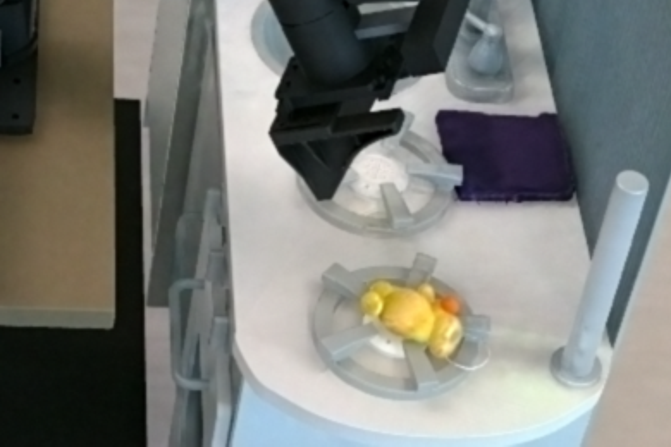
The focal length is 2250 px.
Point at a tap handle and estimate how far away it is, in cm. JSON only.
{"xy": [489, 59], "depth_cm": 198.0}
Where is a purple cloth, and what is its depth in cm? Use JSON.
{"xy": [486, 145], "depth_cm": 193.3}
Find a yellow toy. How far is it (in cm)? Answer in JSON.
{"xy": [405, 305], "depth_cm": 171.8}
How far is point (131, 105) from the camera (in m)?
2.612
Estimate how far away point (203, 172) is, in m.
2.123
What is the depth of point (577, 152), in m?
1.935
